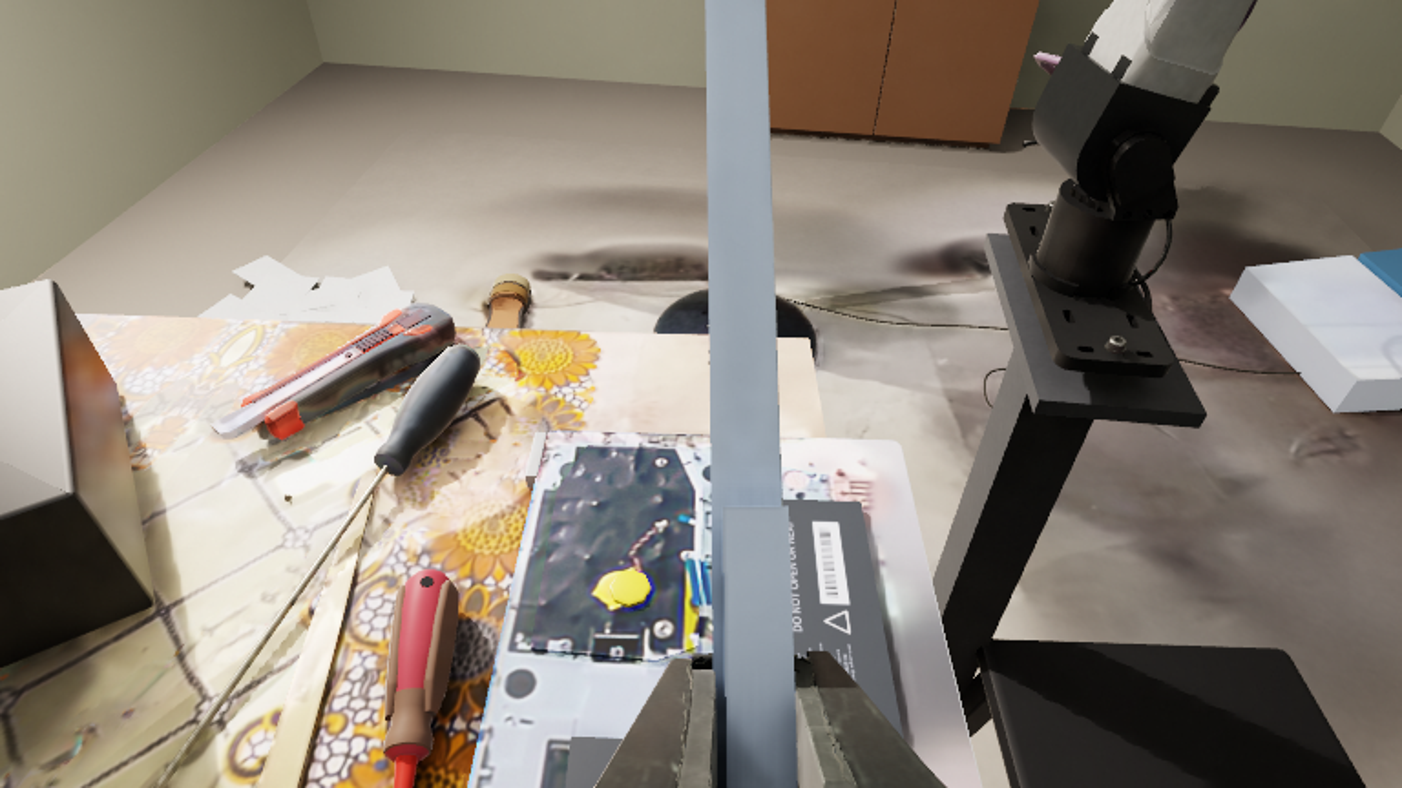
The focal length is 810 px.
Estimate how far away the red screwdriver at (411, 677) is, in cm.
35.7
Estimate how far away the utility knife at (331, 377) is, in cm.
49.9
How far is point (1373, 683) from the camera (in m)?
1.385
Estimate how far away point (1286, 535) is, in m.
1.626
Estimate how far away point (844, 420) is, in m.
1.849
